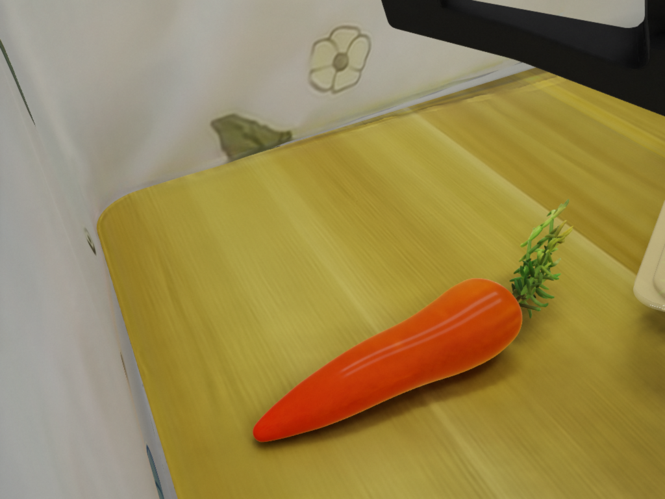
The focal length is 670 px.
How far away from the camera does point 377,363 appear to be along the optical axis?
328 mm

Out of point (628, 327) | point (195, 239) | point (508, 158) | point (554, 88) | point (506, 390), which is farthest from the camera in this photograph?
point (554, 88)

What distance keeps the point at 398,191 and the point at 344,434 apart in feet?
0.730

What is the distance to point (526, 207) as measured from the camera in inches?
18.78

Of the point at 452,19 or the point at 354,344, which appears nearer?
the point at 452,19

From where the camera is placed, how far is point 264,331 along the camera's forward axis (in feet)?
1.305

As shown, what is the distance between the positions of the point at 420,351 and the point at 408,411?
34mm

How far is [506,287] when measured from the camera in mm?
412

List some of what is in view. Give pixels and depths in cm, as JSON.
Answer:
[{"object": "red-orange carrot", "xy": [434, 351], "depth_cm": 33.3}]

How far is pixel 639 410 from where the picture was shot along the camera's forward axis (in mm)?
333

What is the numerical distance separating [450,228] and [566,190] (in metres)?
0.097

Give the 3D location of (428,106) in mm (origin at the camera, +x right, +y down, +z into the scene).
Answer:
(88, -131, 614)

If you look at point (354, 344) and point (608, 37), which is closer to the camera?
point (608, 37)

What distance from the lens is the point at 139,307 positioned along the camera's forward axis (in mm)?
424

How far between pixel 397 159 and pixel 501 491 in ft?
0.989

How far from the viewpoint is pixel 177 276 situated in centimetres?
44.5

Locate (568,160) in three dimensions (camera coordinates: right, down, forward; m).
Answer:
(0.183, -0.069, 0.522)

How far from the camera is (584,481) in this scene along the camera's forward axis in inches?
12.01
